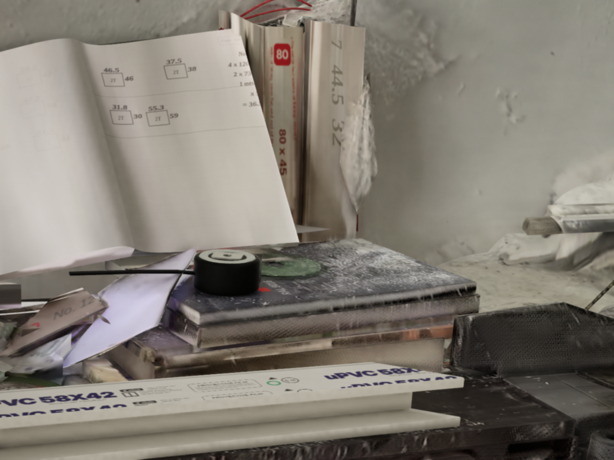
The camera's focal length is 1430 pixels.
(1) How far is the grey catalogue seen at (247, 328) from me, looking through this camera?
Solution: 1.19 m.
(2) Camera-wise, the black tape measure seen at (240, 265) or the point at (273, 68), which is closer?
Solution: The black tape measure seen at (240, 265).
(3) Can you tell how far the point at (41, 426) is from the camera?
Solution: 1.02 m.
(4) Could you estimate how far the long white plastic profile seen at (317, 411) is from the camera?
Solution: 1.11 m.
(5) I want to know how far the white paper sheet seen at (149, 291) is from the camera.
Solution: 1.22 m.
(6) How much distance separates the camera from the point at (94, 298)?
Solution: 1.25 m.
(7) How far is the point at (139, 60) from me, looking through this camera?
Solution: 1.37 m.
